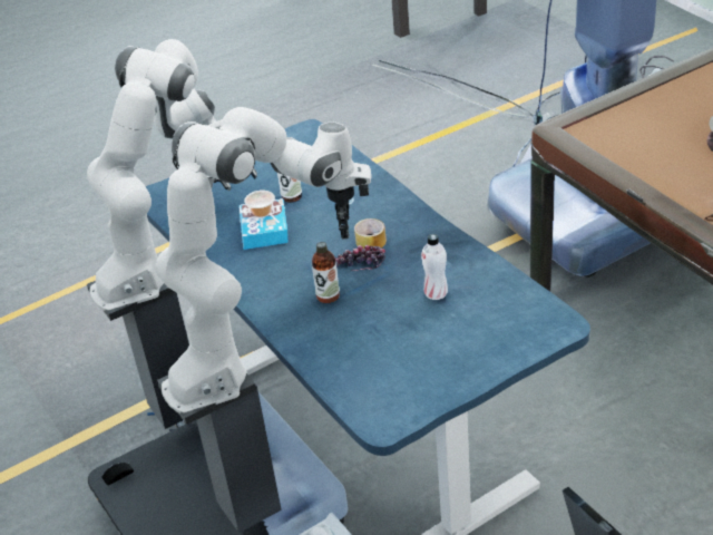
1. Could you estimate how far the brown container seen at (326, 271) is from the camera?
10.4 ft
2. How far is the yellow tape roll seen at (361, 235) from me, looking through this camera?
11.1 ft
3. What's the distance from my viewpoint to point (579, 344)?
10.1 ft
